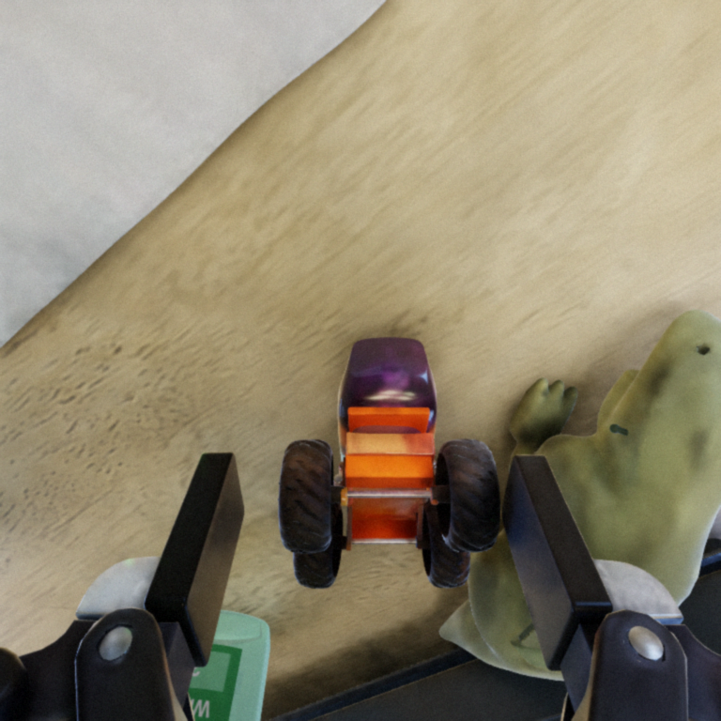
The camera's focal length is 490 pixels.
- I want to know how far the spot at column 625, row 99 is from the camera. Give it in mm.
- 114 mm
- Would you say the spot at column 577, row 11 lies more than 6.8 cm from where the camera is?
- yep
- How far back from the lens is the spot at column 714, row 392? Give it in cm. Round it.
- 11 cm
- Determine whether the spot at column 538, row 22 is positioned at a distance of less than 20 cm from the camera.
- yep
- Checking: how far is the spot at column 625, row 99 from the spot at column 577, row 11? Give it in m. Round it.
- 0.02 m
